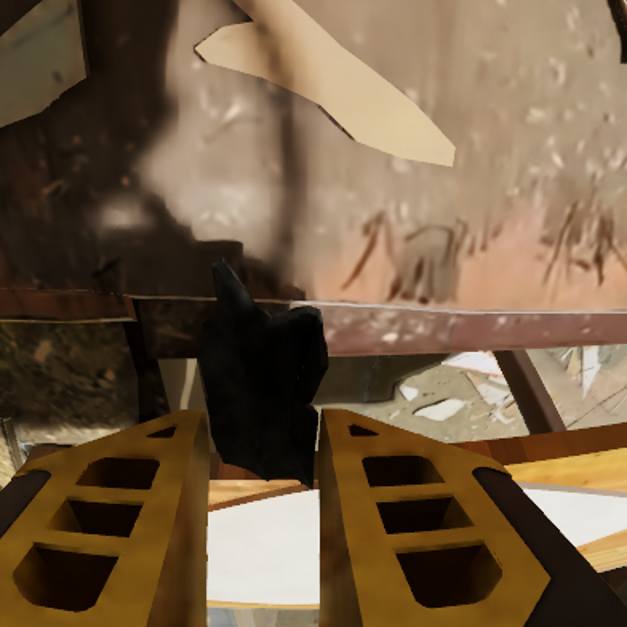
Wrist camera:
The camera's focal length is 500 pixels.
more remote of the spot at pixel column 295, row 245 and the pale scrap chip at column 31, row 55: the spot at pixel column 295, row 245
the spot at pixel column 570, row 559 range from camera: 4.5 cm
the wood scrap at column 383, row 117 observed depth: 8.7 cm
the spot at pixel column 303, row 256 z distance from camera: 10.6 cm
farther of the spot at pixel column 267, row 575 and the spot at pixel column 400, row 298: the spot at pixel column 267, row 575
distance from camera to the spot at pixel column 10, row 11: 7.0 cm
